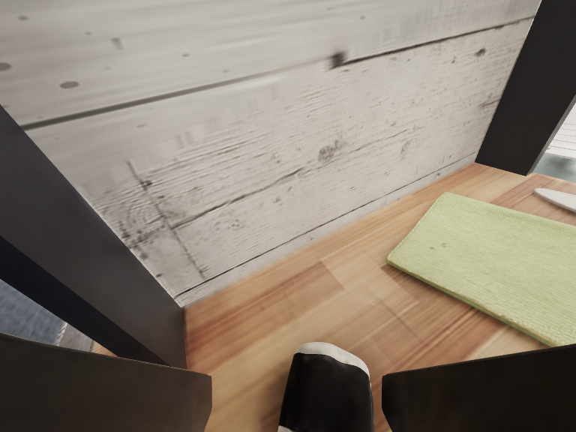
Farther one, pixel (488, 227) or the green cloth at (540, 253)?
Pixel (488, 227) is more distant.
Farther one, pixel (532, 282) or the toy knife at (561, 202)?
The toy knife at (561, 202) is more distant.
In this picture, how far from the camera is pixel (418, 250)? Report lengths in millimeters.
Its depth is about 146 mm.
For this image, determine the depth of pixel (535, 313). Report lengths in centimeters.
Depth: 10.5 cm.
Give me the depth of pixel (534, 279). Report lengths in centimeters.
It's 11.8 cm away.
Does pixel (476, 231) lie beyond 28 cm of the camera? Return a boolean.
false
